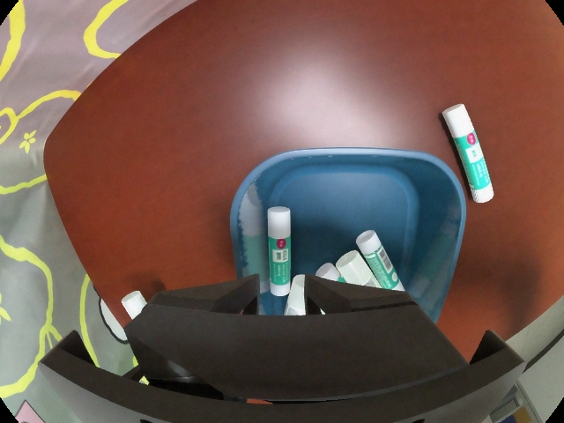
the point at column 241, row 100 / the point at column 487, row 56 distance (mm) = 262
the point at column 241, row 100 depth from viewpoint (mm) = 181
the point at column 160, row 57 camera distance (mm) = 174
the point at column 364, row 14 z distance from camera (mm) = 145
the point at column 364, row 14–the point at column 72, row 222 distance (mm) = 439
